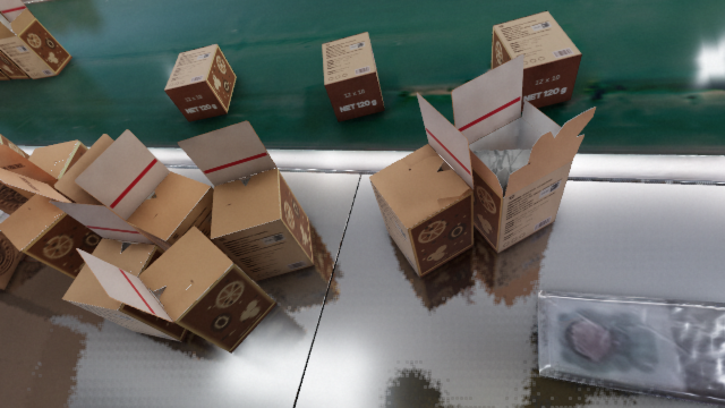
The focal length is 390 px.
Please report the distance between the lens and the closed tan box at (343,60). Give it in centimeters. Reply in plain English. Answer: Relative to the camera, the closed tan box at (343,60) sits at a depth of 56.5 cm.
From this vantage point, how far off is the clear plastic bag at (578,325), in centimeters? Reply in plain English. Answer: Relative to the camera, the clear plastic bag at (578,325) sits at a depth of 35.7 cm.
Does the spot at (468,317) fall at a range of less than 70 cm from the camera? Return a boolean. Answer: true
